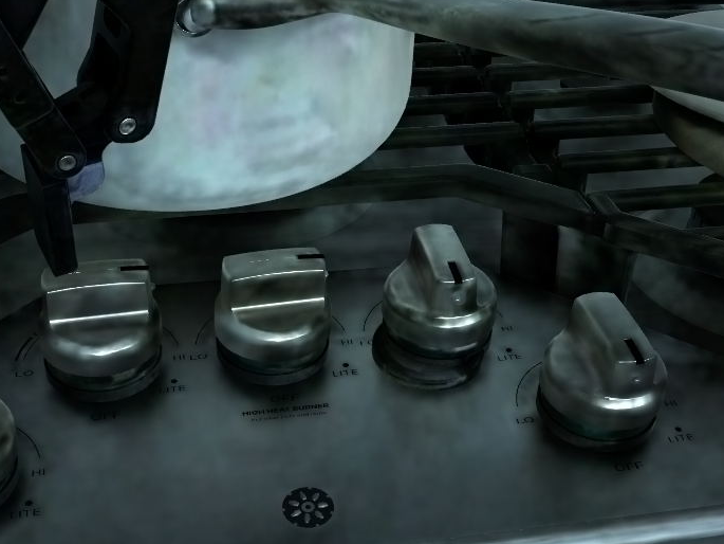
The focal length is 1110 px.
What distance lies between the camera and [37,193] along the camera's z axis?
32.2 centimetres

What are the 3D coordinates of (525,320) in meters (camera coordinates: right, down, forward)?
(0.064, 0.019, 0.438)

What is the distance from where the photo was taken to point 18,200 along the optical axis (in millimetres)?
437

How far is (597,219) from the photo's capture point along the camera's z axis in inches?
17.54

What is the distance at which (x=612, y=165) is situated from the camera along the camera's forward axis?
0.489 meters

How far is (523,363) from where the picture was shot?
0.417 m

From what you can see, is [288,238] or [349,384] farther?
[288,238]

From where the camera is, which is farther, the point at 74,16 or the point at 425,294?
the point at 425,294

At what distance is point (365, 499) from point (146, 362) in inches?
3.66

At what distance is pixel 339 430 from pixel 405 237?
0.189 meters

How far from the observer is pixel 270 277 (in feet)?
1.278

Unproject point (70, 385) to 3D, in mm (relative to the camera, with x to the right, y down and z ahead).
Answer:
(-102, 40, 388)

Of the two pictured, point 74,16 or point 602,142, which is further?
point 602,142

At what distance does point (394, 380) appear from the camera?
0.406 m

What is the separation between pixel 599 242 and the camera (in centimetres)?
44.6

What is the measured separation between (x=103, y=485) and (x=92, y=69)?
133mm

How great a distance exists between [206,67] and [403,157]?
26.6 centimetres
